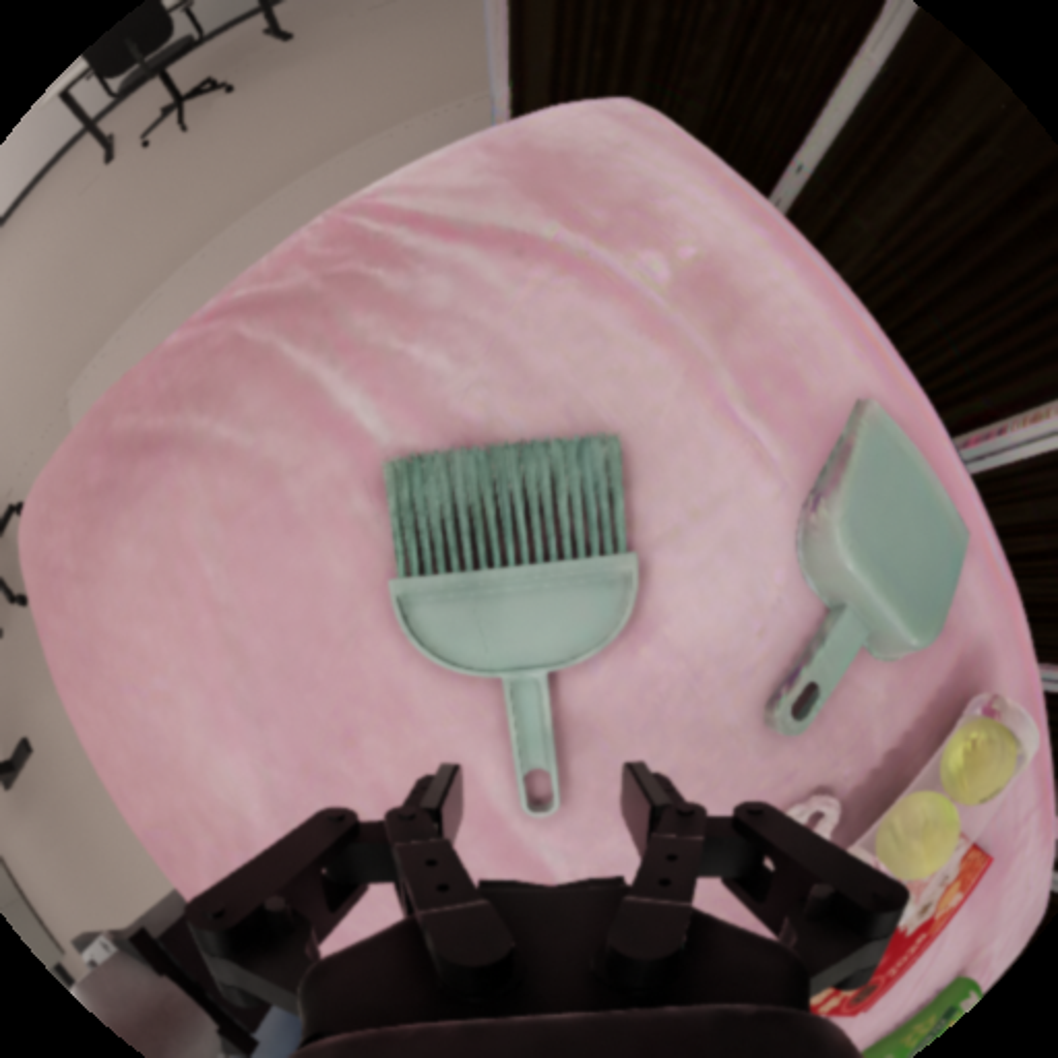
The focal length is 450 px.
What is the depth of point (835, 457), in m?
0.227
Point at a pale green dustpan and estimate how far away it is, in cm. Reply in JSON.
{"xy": [879, 561], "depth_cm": 19.8}
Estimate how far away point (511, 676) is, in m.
0.208
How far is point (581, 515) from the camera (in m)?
0.218
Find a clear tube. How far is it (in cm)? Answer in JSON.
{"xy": [945, 794], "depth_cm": 15.9}
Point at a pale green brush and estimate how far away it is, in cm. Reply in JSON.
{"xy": [534, 639], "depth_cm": 21.3}
